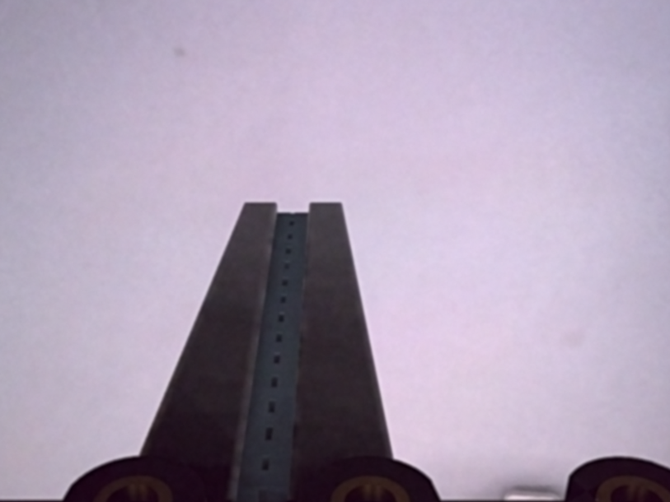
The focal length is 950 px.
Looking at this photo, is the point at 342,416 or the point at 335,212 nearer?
the point at 342,416

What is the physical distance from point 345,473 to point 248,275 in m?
0.045

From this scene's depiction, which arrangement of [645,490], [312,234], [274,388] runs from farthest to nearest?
[312,234], [274,388], [645,490]

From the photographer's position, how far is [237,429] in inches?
3.50

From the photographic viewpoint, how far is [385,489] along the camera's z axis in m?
0.073

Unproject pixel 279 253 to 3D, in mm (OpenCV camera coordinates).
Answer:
(-7, 0, 123)

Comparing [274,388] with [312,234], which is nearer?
[274,388]

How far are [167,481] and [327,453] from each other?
1.7 cm

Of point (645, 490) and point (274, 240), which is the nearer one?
point (645, 490)

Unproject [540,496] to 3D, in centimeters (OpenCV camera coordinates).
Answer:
(7.5, 9.0, 34.6)

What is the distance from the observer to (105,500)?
0.072m

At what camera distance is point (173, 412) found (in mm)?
91

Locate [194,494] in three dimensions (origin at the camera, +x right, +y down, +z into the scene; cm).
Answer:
(-1.1, 1.9, 7.3)

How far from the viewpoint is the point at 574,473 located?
0.075 metres

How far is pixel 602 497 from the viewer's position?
72 millimetres

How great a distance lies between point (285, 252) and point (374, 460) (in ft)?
0.167

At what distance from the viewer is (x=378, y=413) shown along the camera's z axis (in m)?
0.091

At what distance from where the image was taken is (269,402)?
9.4 cm

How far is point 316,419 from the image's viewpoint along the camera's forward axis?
0.090m

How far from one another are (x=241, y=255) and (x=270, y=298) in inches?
0.41

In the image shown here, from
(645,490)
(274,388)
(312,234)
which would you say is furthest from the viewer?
(312,234)
